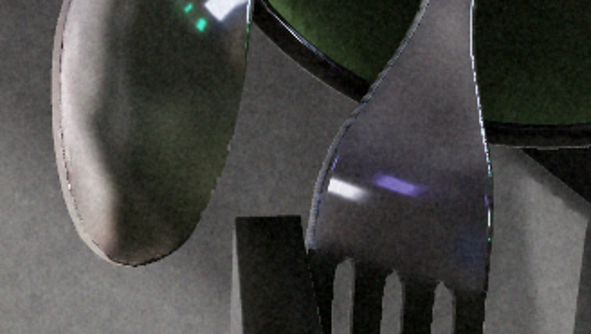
Query: how far between the silver fork near [417, 203] and the silver spoon near [179, 67]
Tell me briefly.
Result: About 1.4 in.
Query: What depth would a depth sensor at the camera report for the silver spoon near [179, 67]? Tell me briefly.
Result: Roughly 6.8 in.
Query: Can you tell how far the surface at [373, 148] is from the camera? Tell me briefly.
Result: Its depth is about 7.4 in.
Query: From the camera's point of view, is the surface at [85, 0] more than 12 in away? Write 1 for yes and 0 for no.
Result: 0
Query: Depth-wise, the surface at [172, 186] or the silver fork near [417, 203]: which comes first? Tell me briefly.
Result: The surface at [172, 186].
Query: If you measured straight from the surface at [411, 289] to the surface at [85, 0] with a ruler, what would you get? Tell me briefly.
Result: It's about 2.2 in.
Query: Give an estimate of the distance between the surface at [424, 2] and the surface at [172, 186]. Tell me briefly.
Result: About 1.8 in, straight-line.
Query: Can you measure the surface at [177, 152] to the surface at [121, 15]? Tell me briefly.
Result: Just about 0.6 in.
